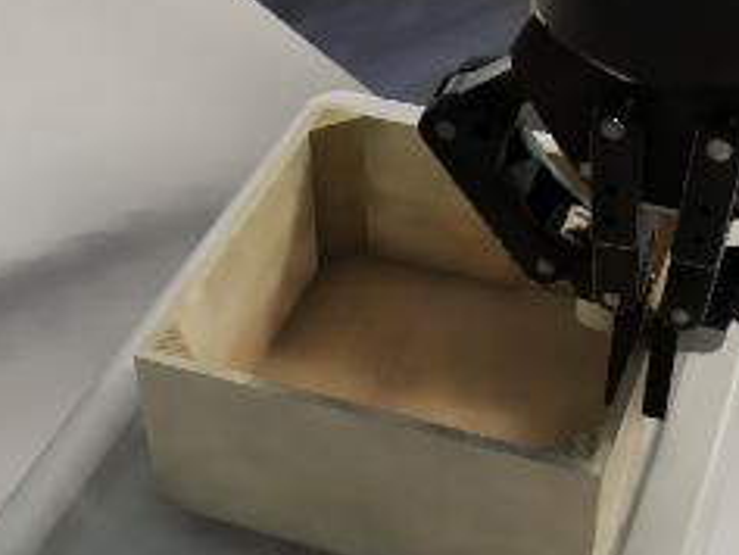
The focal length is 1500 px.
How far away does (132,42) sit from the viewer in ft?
2.87

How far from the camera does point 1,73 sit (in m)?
0.85

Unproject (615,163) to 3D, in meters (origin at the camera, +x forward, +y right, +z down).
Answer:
(0.363, 0.059, -0.027)

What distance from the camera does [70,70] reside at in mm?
854

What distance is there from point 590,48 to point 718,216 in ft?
0.20

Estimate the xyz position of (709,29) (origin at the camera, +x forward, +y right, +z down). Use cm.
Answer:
(31.1, 7.0, -5.1)

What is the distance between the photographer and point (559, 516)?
1.261ft

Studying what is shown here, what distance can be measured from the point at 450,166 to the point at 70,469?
0.539 ft

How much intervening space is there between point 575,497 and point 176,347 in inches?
4.54

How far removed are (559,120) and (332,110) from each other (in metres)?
0.14

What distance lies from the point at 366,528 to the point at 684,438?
11.7 centimetres

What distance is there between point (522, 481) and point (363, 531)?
59mm

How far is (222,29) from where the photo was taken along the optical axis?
884 mm

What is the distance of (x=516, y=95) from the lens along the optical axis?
0.38m

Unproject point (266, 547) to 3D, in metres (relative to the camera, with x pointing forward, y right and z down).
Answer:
(0.449, -0.031, 0.081)

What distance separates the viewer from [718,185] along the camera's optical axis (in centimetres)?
35.6

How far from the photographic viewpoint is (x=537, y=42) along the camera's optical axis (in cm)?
35.8

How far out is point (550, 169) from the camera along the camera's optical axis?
40.6cm
